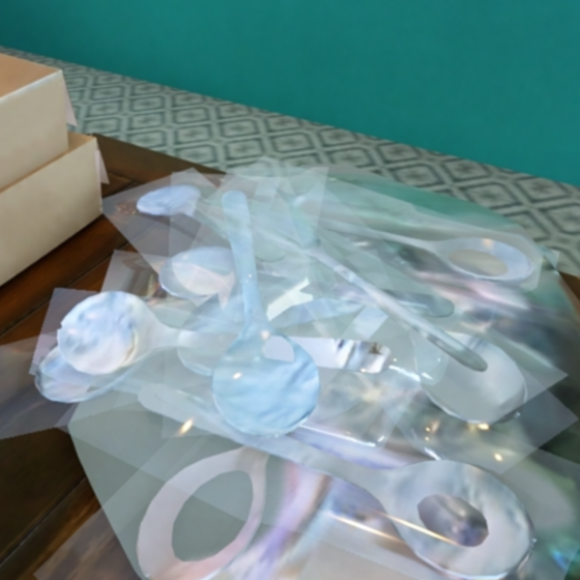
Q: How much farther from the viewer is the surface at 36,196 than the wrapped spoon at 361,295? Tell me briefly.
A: Just about 78 mm.
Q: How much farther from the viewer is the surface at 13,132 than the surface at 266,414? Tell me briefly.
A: Just about 77 mm.
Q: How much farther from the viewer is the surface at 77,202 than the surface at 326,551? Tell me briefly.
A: Just about 162 mm.
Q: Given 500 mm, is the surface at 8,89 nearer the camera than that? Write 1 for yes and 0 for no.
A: 1
